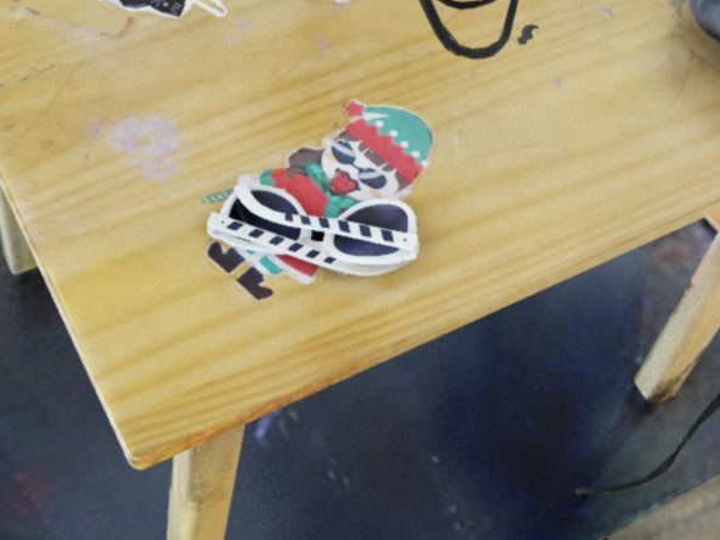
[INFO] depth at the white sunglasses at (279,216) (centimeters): 71.0
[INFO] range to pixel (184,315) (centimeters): 69.7
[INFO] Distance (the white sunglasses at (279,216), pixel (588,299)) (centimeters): 70.6
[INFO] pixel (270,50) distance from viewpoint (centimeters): 79.7
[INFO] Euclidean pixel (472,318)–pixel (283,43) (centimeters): 22.5
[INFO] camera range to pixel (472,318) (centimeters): 72.4
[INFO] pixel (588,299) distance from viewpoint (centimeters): 134.8
